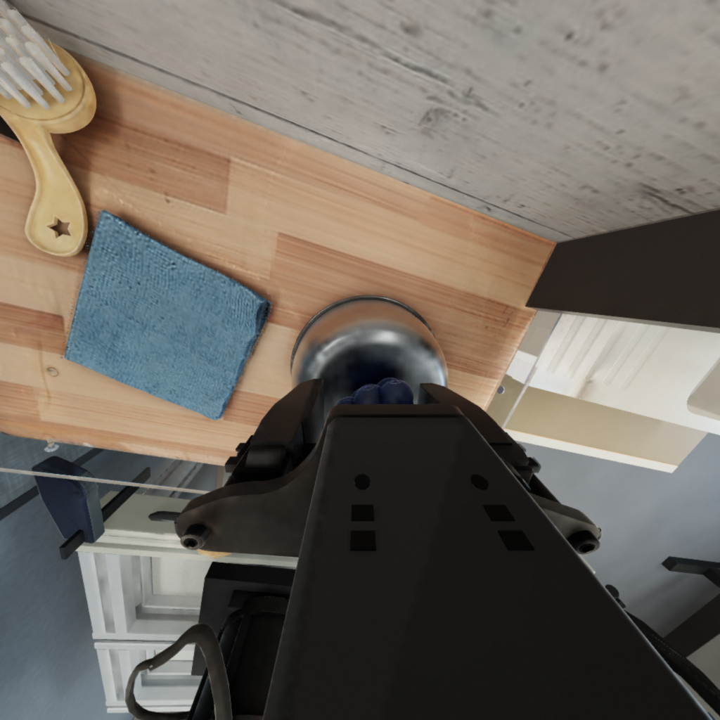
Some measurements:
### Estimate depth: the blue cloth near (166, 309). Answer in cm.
14.1 cm.

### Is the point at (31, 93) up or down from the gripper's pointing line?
Up.

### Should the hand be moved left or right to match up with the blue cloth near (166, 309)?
Left.

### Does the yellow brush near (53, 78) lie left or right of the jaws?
Left.

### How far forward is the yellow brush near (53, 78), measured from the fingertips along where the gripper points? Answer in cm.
4.1 cm.

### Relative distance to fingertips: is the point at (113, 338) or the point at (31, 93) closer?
The point at (113, 338).

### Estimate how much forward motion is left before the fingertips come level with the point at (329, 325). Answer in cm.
2.5 cm.

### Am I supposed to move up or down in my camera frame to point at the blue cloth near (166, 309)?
Up.

